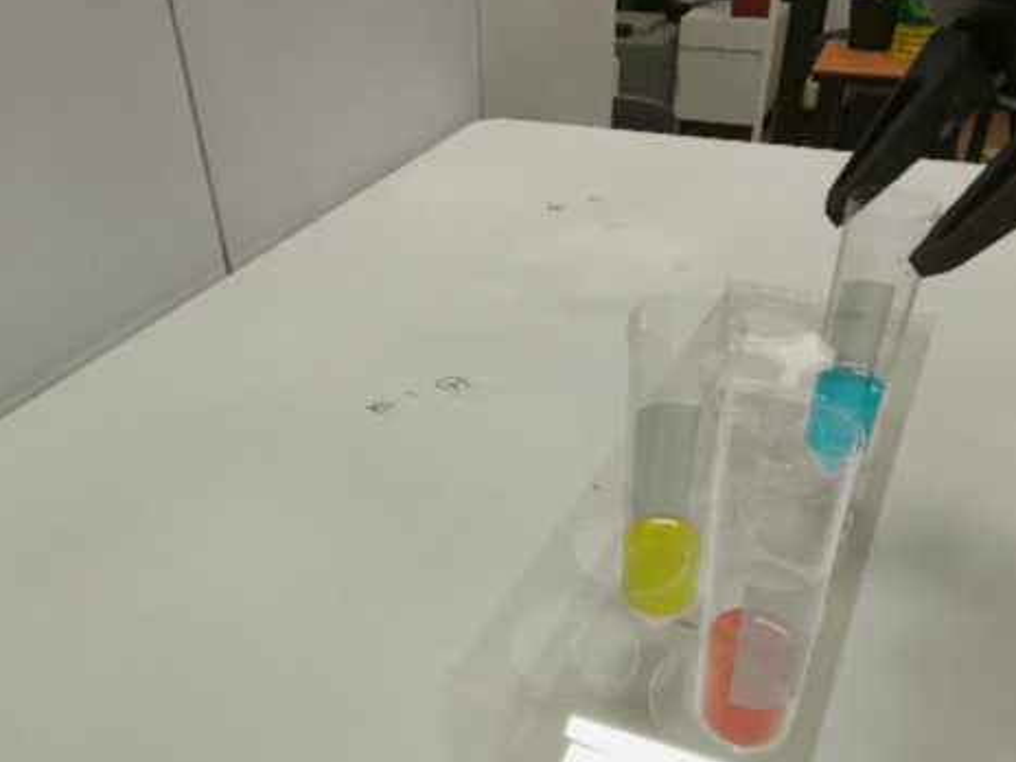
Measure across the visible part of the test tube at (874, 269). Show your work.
Actual size ~ 6.0 cm
Opposite edges: (849, 354), (899, 188)
Size in the image = sqrt((899 - 849)**2 + (354 - 188)**2) = 173 px
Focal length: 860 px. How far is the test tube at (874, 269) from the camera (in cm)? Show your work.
Distance from the camera = focal length * actual size / size in the image = 860 * 6.0 / 173 = 29.8 cm
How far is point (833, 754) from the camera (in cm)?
26.2
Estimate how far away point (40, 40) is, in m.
0.400
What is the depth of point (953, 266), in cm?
27.6
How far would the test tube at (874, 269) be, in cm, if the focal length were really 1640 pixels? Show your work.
Distance from the camera = focal length * actual size / size in the image = 1640 * 6.0 / 173 = 56.9 cm
